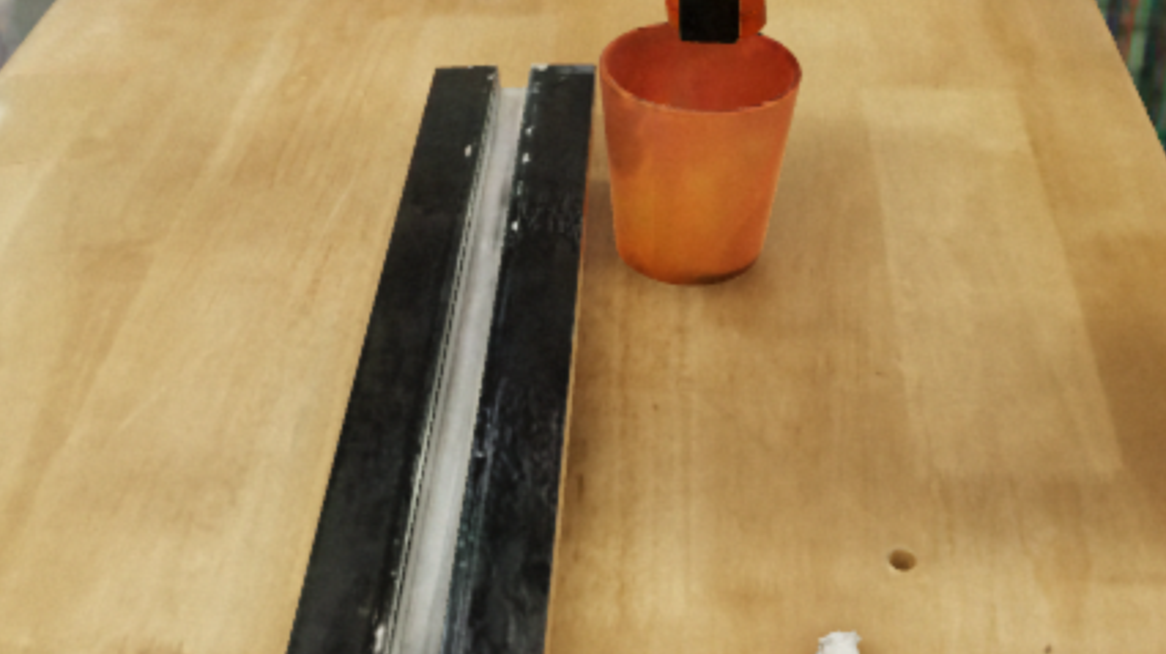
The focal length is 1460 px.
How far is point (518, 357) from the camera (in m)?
0.459
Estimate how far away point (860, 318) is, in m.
0.555
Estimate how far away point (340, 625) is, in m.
0.377
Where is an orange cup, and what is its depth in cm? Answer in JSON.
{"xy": [734, 129], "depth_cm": 52.2}
